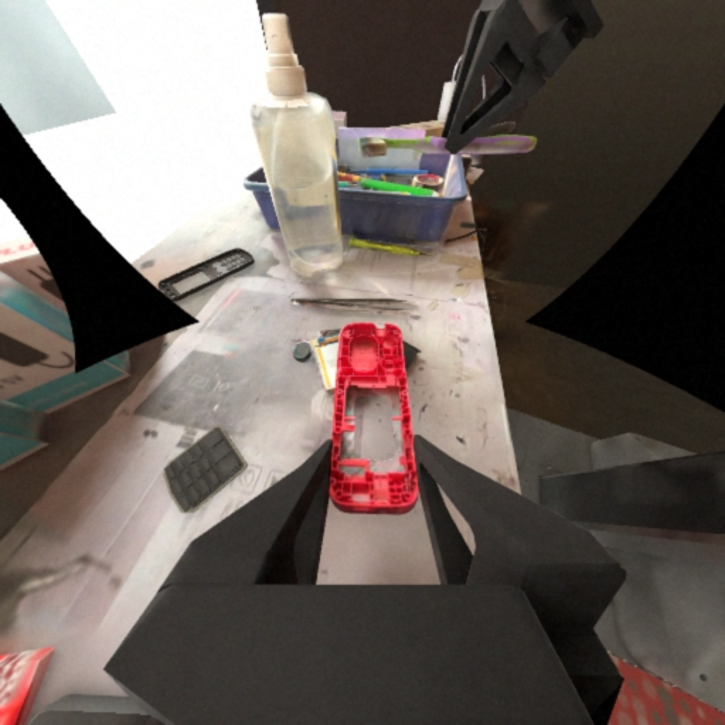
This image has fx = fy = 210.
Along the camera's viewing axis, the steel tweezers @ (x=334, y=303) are 23.6 centimeters out.
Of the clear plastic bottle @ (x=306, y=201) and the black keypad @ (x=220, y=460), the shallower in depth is the black keypad.
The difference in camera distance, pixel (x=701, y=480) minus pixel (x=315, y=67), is -15.3 centimeters.
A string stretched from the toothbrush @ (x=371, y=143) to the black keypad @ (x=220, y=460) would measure 33.2 centimeters.
